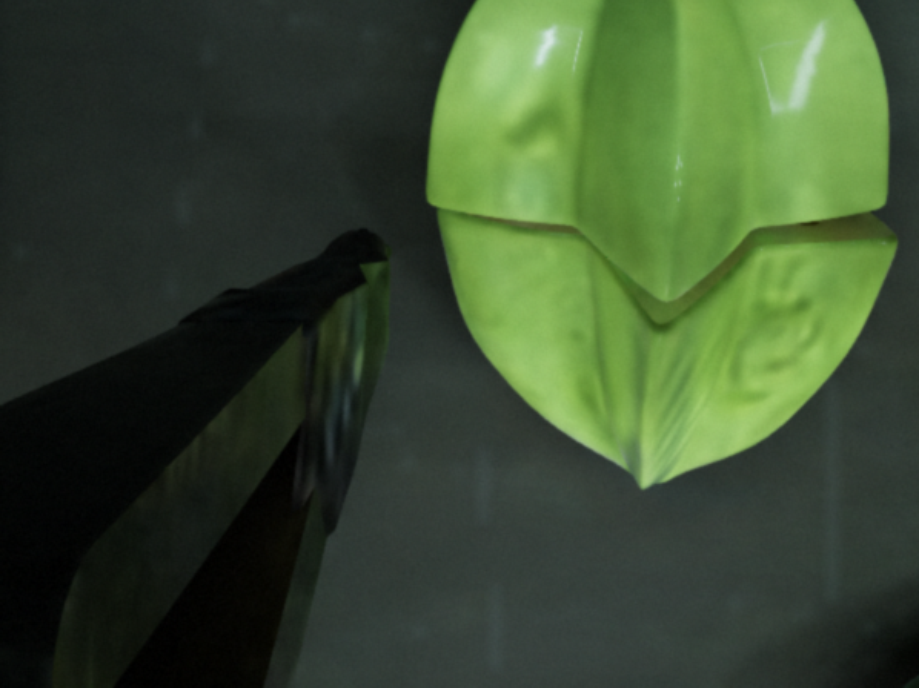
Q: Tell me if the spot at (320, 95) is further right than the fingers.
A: No.
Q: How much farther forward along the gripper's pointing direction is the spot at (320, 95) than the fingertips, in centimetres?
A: 3.4 cm.
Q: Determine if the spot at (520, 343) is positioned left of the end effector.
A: Yes.
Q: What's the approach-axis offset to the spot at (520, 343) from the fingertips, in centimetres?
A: 0.6 cm.
